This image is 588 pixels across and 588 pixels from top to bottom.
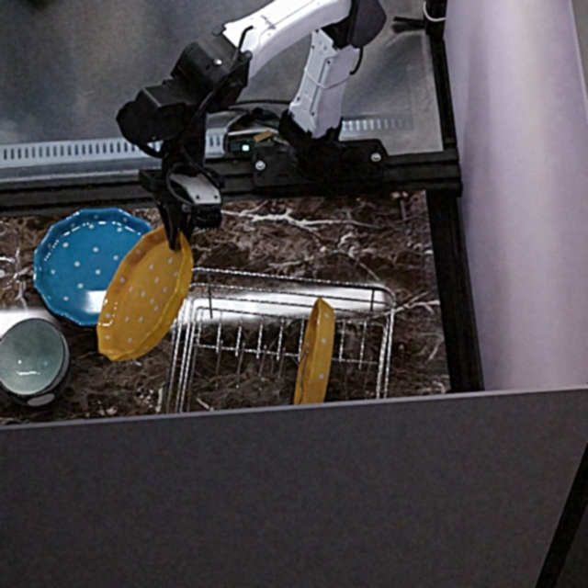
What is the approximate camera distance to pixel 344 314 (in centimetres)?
277.7

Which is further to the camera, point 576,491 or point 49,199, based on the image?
point 49,199

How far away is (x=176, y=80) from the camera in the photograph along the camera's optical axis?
7.902 feet

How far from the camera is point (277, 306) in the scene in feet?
9.133

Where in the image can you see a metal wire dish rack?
(378, 391)

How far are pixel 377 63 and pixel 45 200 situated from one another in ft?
1.861

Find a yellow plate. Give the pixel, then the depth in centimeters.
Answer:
[136,331], 248.3 centimeters

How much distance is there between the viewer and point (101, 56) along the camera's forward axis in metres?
2.979

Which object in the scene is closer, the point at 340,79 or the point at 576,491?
the point at 576,491

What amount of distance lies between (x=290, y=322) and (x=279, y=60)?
0.460 meters

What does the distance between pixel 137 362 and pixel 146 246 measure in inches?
9.93

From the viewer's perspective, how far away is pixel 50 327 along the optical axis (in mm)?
2679

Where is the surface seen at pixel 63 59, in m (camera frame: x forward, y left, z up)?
(2.977, 0.365, 0.373)

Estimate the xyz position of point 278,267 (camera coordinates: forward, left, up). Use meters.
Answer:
(2.813, 0.023, 0.039)

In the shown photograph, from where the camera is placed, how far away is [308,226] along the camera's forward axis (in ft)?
9.331

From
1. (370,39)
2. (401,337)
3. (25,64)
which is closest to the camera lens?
(370,39)

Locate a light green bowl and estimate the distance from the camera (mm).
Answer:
[28,371], 2707 mm

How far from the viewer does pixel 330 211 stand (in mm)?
2855

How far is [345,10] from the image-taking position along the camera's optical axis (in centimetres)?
247.7

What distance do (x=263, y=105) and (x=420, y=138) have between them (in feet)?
0.826
